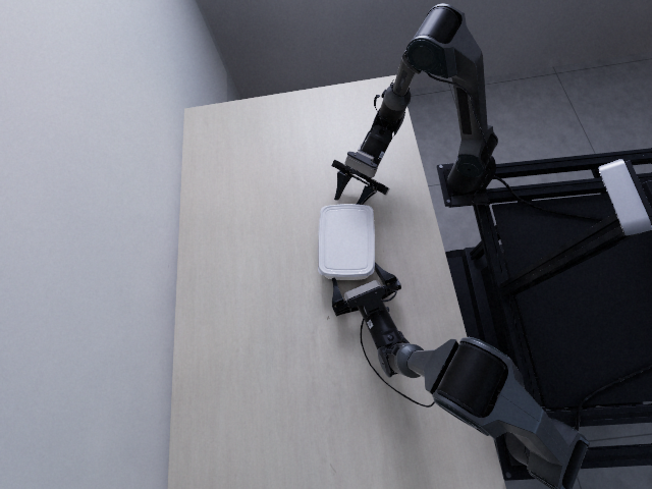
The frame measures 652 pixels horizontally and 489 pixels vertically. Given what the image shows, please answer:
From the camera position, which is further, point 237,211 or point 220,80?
point 220,80

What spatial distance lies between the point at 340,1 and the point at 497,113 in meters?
1.03

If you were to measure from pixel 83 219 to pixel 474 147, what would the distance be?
764 mm

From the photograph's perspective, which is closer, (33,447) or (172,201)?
(33,447)

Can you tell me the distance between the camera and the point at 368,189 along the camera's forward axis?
0.85m

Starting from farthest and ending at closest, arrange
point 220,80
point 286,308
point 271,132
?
point 220,80, point 271,132, point 286,308

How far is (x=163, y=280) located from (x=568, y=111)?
7.064 feet

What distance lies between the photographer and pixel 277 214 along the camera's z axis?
0.93 metres

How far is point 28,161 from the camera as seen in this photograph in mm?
499

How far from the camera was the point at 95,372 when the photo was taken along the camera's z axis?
571mm

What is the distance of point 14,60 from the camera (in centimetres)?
50.1

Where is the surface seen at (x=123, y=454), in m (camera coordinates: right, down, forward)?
(-0.363, 0.378, 0.611)

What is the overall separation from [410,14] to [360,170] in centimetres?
122.5

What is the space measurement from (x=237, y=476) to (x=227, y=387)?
17.8 cm

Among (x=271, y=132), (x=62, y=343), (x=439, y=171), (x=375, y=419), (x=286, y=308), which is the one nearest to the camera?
(x=62, y=343)

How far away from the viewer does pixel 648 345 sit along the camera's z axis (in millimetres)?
751

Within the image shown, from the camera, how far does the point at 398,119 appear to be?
79.6cm

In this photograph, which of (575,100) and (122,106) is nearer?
(122,106)

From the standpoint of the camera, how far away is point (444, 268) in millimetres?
841

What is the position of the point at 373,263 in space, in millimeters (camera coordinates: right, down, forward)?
(111, 44, 796)

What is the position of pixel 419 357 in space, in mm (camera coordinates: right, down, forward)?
(147, 178, 538)

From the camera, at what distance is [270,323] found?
2.724ft

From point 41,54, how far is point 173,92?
510 mm
